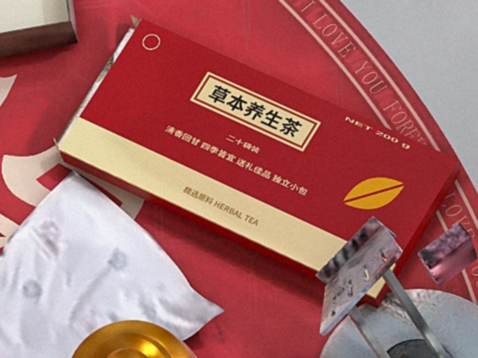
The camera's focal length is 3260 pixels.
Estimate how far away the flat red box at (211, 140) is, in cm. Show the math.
Physical size ≈ 28.7 cm
Edge pixels: (91, 87), (421, 235)
Size in pixels = √((421 - 91)² + (235 - 87)²) = 362 px
Distance = focal length × physical size / size in pixels = 3260 × 28.7 / 362 = 258.5 cm
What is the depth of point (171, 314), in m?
2.462
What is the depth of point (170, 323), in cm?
245.9
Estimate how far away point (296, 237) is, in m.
2.452
